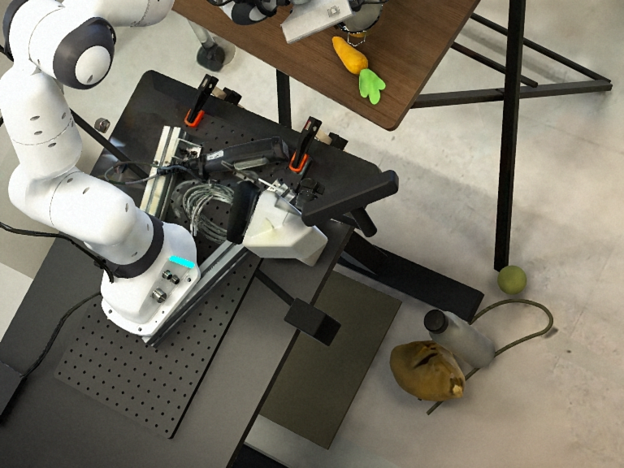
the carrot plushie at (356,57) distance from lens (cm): 336
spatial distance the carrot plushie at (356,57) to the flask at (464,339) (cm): 69
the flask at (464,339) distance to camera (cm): 370
